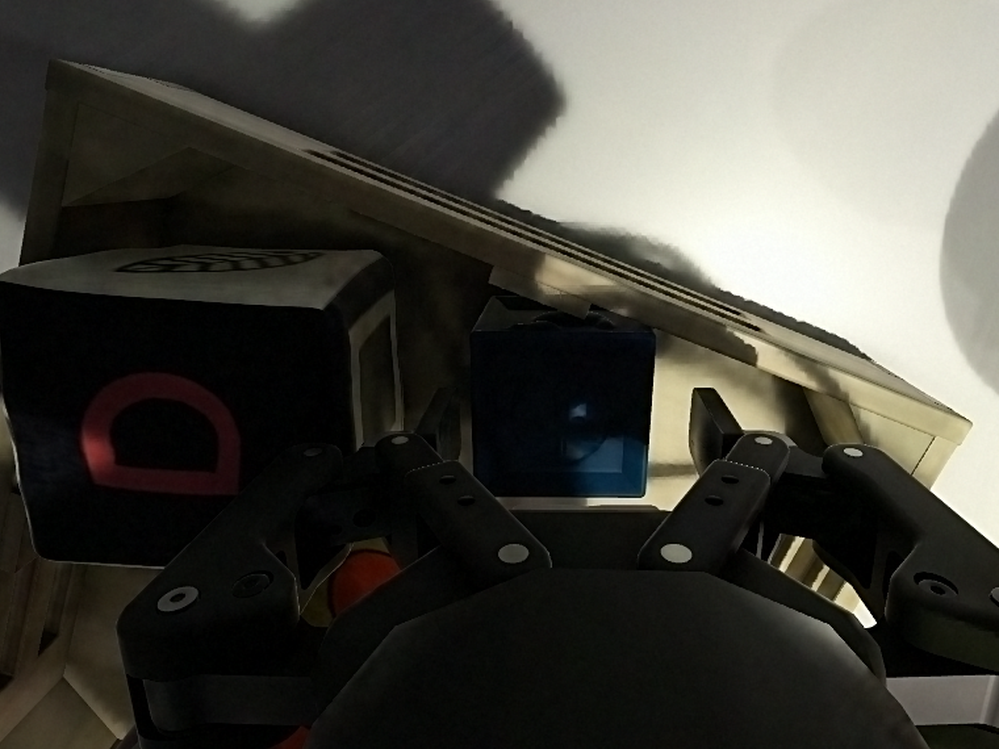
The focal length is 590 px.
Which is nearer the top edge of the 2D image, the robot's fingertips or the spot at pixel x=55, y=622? the robot's fingertips
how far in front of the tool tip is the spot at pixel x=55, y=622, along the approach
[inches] approximately 1 inch
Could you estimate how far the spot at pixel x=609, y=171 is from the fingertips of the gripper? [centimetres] approximately 9 centimetres
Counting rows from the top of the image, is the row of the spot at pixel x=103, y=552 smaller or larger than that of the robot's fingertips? larger
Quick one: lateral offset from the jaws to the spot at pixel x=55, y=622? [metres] left 0.22 metres
